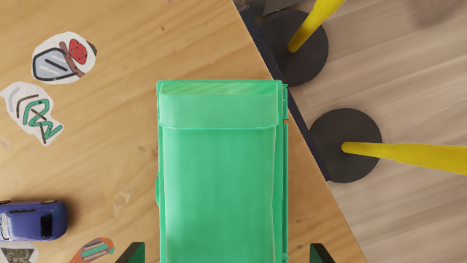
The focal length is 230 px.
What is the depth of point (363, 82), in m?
1.111
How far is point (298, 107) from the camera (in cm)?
111.7
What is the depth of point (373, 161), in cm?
110.4
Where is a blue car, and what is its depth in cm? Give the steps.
Pixel: (49, 228)
Endpoints: (33, 201), (33, 241)
Size in the image = 241 - 201 = 40 px
Actual size: about 3.2 cm
Distance = focal length * actual size / size in the image = 230 * 3.2 / 40 = 18.4 cm
